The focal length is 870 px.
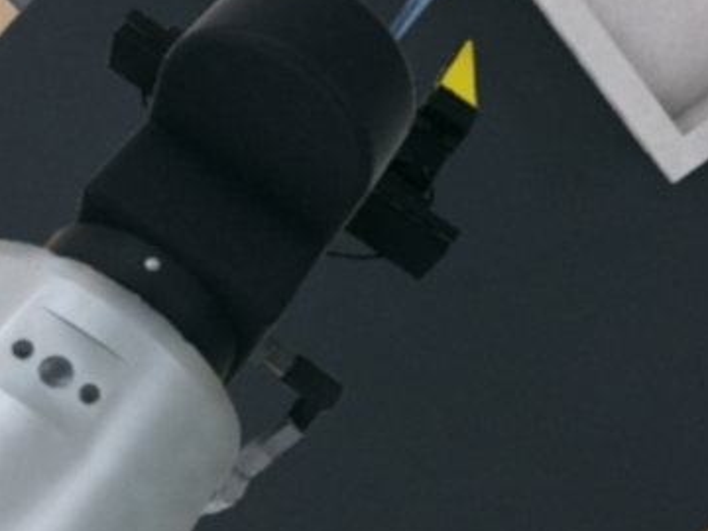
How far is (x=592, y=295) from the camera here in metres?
0.704

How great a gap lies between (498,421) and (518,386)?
34 mm

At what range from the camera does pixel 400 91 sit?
0.758 feet

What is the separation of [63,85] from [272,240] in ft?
1.681

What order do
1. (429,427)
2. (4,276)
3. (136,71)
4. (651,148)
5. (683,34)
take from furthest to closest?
(429,427)
(683,34)
(651,148)
(136,71)
(4,276)

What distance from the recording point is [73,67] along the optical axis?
686 mm

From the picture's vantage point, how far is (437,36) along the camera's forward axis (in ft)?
2.225

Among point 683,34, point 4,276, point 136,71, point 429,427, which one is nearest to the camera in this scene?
point 4,276

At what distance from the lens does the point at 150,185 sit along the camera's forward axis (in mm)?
236

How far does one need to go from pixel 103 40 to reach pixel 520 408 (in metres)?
0.449

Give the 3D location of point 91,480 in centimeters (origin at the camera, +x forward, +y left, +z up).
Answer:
(18.3, 5.7, -4.7)

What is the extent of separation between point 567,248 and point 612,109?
11.1 cm

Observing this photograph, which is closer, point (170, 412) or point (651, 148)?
point (170, 412)

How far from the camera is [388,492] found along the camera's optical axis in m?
0.731

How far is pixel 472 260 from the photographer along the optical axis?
0.702 meters

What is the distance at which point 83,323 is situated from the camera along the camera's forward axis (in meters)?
0.195

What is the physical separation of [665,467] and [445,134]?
1.622 ft

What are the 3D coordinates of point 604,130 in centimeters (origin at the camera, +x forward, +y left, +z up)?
(68.6, -19.1, 10.3)

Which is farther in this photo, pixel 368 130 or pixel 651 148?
pixel 651 148

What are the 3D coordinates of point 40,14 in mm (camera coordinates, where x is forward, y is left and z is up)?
(681, 252, 202)

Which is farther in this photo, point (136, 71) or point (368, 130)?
point (136, 71)

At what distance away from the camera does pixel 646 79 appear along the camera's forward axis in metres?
0.676
